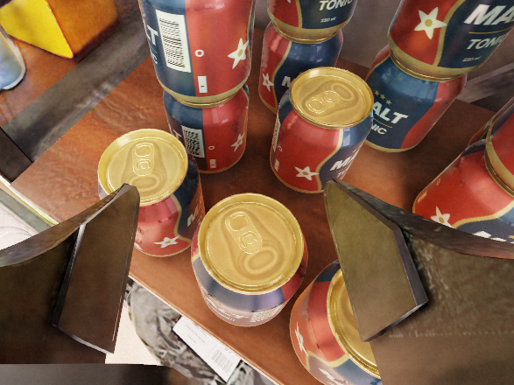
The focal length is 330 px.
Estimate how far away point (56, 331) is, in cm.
8.7
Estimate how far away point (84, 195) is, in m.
0.29
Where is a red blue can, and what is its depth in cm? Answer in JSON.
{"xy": [327, 113], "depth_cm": 21.6}
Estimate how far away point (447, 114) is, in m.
0.32
